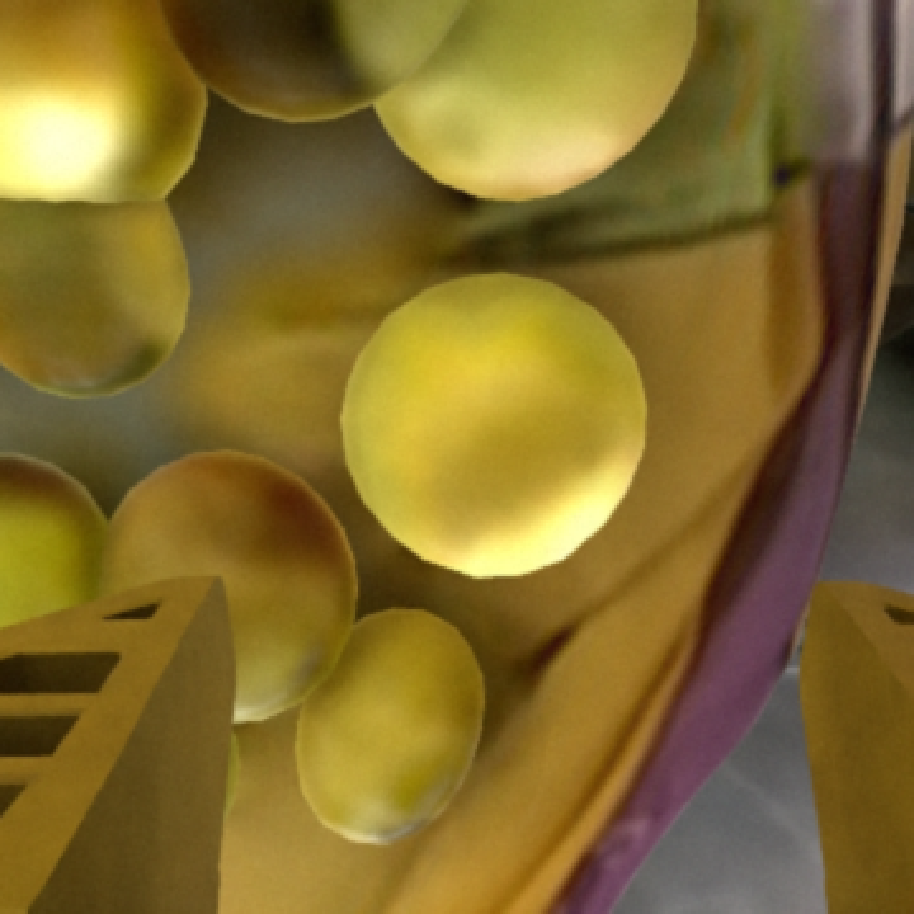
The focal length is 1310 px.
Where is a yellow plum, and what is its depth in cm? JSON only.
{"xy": [514, 430], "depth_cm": 15.5}
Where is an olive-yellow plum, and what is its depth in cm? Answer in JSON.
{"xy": [69, 290], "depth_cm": 13.3}
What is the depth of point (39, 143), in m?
0.124
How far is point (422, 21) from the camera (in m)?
0.123
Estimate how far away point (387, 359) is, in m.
0.163
